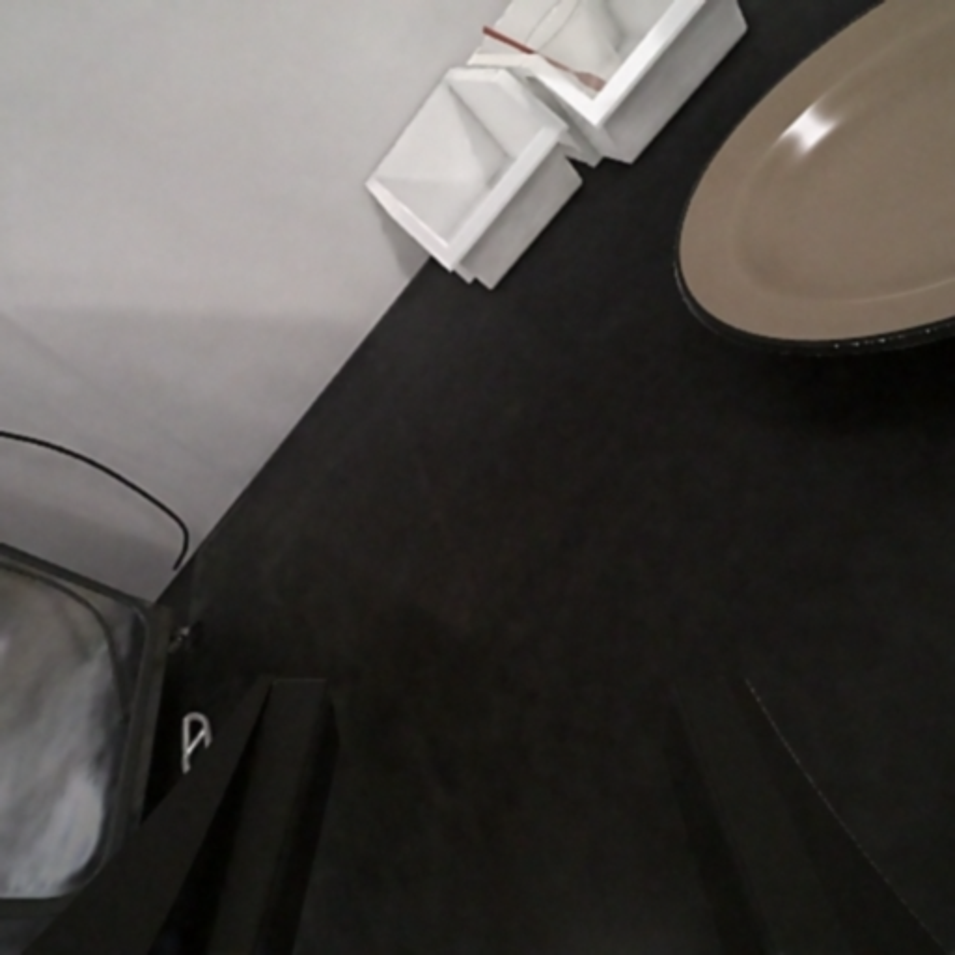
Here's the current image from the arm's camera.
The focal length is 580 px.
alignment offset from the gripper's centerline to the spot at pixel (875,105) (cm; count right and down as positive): (+20.9, -11.6)
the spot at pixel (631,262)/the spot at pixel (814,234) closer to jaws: spot at pixel (814,234)
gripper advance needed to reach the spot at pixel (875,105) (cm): 29.3
